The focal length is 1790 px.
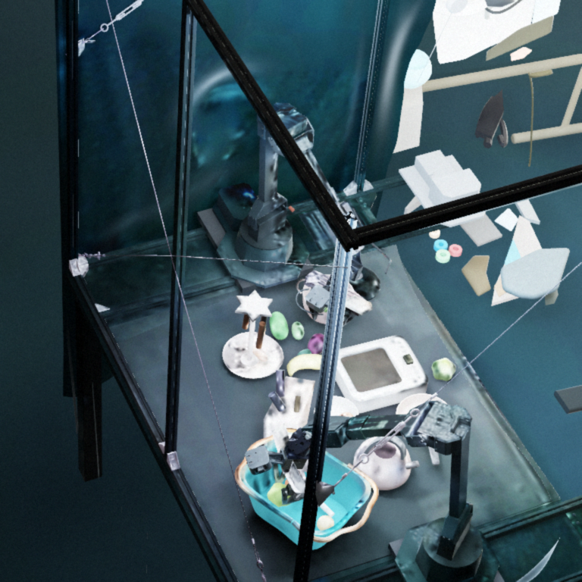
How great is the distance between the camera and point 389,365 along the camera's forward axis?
4.044m

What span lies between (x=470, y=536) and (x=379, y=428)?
35.5cm

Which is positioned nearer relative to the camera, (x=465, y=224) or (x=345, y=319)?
(x=345, y=319)

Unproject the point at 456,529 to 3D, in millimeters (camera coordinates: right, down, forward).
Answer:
(330, 475, 3563)

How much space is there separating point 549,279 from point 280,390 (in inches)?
39.39

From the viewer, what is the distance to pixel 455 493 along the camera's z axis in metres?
3.512

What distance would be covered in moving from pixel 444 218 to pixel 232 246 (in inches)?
66.02

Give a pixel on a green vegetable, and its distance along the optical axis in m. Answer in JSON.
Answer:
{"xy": [277, 330], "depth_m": 4.110}

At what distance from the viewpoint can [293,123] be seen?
3919 mm

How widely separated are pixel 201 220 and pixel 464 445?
1153 mm

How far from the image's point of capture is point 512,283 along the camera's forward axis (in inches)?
178.61

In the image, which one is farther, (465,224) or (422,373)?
(465,224)

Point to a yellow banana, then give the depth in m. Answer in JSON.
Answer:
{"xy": [312, 359], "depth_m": 4.052}

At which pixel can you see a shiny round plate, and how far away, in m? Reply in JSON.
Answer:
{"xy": [233, 362], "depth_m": 4.066}

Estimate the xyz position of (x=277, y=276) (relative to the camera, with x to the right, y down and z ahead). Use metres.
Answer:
(-0.031, -0.033, 4.207)

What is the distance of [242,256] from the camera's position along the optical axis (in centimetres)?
420.8

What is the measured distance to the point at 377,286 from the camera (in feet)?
13.951

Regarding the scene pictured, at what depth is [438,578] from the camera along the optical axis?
365.5 centimetres

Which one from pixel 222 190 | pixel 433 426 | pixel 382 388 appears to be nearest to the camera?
pixel 433 426

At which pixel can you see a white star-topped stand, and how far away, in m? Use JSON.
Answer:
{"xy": [261, 305], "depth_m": 3.937}

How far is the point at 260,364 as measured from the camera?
406.7 cm
